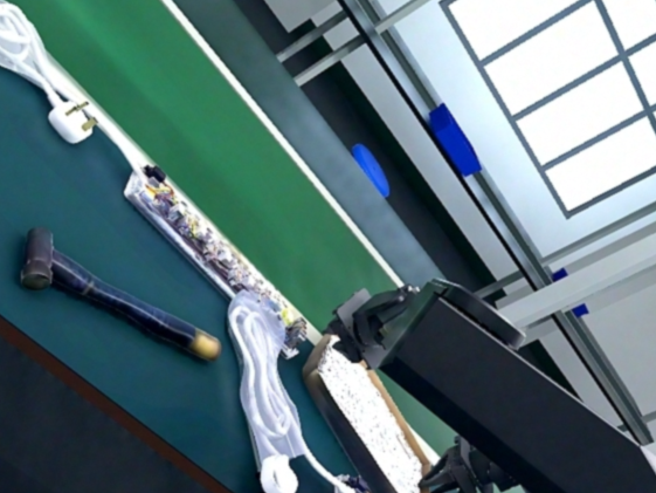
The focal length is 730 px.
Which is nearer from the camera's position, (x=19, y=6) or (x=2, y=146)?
(x=2, y=146)

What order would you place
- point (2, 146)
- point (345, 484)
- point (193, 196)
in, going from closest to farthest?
1. point (2, 146)
2. point (345, 484)
3. point (193, 196)

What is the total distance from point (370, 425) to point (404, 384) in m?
0.510

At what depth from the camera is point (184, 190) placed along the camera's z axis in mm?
1043

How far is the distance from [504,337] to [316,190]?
0.984 metres

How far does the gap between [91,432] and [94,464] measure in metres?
0.076

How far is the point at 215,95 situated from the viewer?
133.5 centimetres

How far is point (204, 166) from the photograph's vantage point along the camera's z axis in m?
1.140

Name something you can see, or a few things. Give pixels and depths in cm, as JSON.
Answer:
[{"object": "power strip", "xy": [152, 207], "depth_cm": 90.2}, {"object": "hammer", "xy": [60, 267], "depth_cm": 69.0}, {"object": "white cable coil", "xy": [249, 317], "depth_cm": 95.4}, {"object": "white cord", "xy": [339, 485], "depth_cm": 95.8}, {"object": "shallow open-top box", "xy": [352, 444], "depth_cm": 106.0}]

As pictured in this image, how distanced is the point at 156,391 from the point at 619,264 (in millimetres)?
1340

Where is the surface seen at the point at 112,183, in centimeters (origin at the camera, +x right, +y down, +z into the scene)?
(-26.0, -7.6, 88.2)

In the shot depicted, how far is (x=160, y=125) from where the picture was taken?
1.079 meters

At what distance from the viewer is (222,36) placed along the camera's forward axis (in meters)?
1.524

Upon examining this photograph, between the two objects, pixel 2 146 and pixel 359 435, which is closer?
pixel 2 146

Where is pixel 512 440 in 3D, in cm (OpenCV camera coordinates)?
(14.9, 15.7, 59.2)

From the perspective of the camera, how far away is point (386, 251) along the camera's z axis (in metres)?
1.818

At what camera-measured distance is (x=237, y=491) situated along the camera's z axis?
2.622 ft

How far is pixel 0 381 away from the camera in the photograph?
61.06 inches
